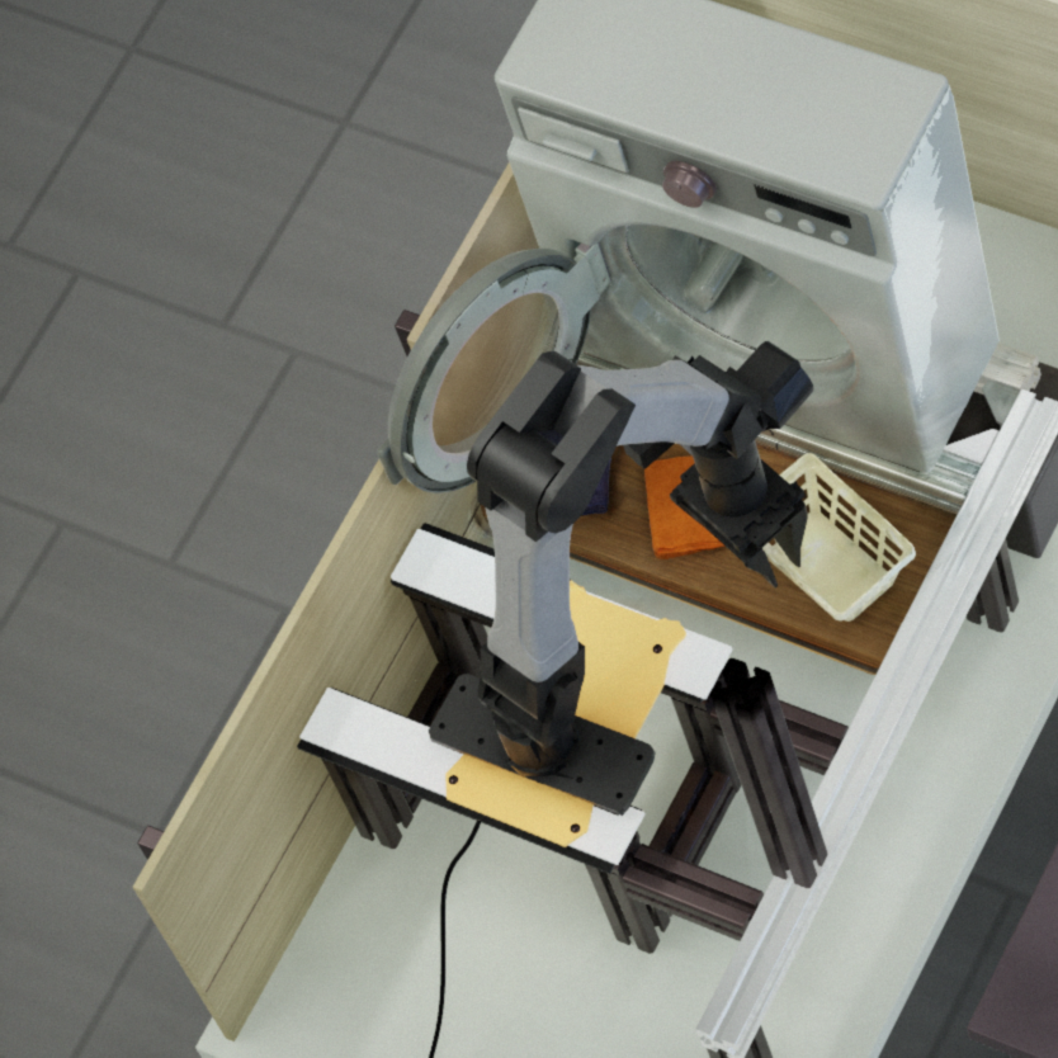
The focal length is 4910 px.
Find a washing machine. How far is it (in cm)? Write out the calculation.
Pixel: (887, 255)
Edges: (510, 125), (990, 294)
Span in pixels = sqrt((990 - 510)**2 + (294 - 125)**2) = 509 px
True span ~ 47.3 cm
Depth = focal length * true span / span in pixels = 4910 * 47.3 / 509 = 456.3 cm
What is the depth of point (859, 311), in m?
4.282
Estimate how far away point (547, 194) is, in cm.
437.4
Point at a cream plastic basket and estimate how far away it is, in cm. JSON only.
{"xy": [834, 570], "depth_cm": 451.4}
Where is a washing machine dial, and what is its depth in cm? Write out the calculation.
Pixel: (689, 190)
Edges: (663, 172), (712, 197)
Span in pixels = sqrt((712 - 663)**2 + (197 - 172)**2) = 55 px
True span ~ 4.8 cm
Depth = focal length * true span / span in pixels = 4910 * 4.8 / 55 = 428.5 cm
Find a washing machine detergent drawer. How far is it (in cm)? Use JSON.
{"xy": [607, 151], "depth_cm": 426.9}
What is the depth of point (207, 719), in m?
5.544
